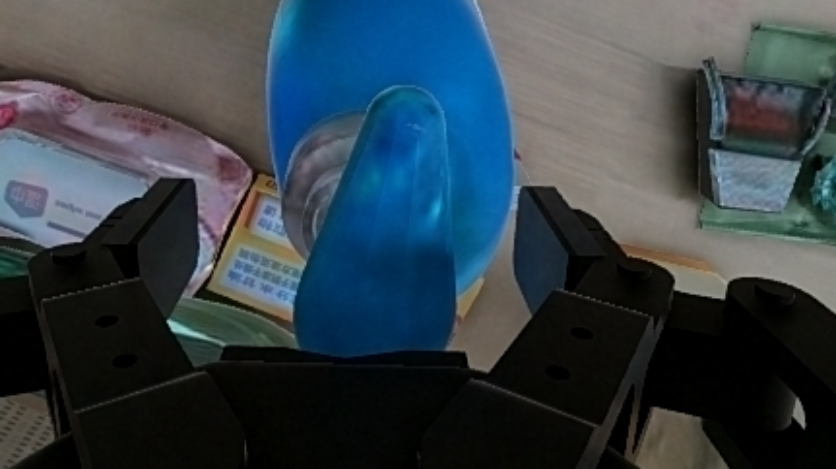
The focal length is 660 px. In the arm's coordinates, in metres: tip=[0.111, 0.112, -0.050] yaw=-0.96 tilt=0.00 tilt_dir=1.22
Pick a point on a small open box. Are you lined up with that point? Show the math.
Small open box: pixel (741, 113)
Where the gripper would land: (358, 192)
Error right in the picture ≈ 0.201 m
Error up in the picture ≈ -0.022 m, ignoring height (the point only appears above the landing spot because of the viewpoint)
Picture right, in the arm's axes = (cos(yaw), sin(yaw)) = (cos(-0.96), sin(-0.96)) = (0.574, -0.819)
Picture up, in the arm's axes = (-sin(yaw), cos(yaw)) = (0.819, 0.574)
Move = error right · picture right + error up · picture up = 0.201 · (0.574, -0.819) + (-0.022) · (0.819, 0.574) = (0.097, -0.177) m
Target = tip + move = (0.111, 0.112) + (0.097, -0.177) = (0.208, -0.065) m
Length of the move = √(0.097² + (-0.177)²) = 0.202 m
Lined up (within 0.02 m)? 0.202 ≥ 0.02, so no
